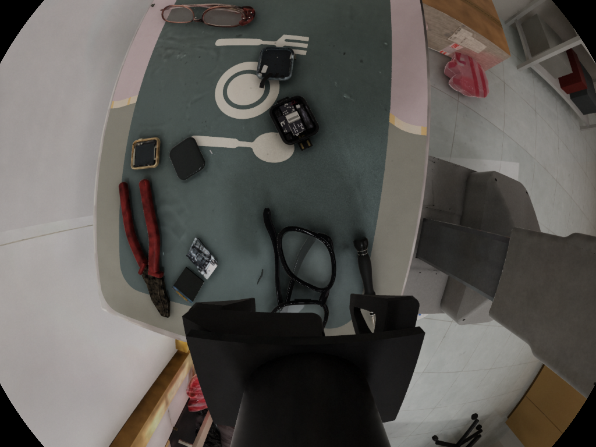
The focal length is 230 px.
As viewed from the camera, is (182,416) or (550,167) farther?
(550,167)

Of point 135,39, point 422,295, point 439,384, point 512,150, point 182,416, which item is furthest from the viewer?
point 439,384

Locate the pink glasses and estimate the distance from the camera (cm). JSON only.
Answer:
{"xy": [226, 16], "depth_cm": 19.0}

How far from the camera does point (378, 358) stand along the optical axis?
3.31 inches

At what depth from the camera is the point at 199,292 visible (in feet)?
0.819

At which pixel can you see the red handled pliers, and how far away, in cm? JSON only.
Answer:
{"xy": [152, 269], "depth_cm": 23.2}

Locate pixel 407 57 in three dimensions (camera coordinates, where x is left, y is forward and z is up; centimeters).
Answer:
(-13.6, 21.4, 20.5)

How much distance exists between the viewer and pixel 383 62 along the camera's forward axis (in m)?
0.216

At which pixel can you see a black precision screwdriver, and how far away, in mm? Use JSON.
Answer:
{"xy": [366, 274], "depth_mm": 232}

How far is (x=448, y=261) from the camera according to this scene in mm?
473

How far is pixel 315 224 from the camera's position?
0.240m

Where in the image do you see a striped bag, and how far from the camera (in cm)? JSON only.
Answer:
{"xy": [471, 79], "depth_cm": 69.3}

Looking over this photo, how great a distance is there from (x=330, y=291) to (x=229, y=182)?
0.527 ft

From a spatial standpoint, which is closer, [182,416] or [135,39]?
[135,39]

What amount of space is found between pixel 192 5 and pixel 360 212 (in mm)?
344

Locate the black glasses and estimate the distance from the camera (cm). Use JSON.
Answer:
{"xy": [300, 261], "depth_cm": 23.6}

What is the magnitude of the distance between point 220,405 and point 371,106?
284 millimetres

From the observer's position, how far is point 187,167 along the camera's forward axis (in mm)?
227

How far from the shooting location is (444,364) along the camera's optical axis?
0.976 meters

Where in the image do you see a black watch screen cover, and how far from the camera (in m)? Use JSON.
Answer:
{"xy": [190, 153], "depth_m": 0.225}

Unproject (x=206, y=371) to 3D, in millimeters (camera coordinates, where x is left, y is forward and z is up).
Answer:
(41, 85, -66)

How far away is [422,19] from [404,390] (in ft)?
1.348

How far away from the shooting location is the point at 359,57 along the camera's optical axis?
0.216m
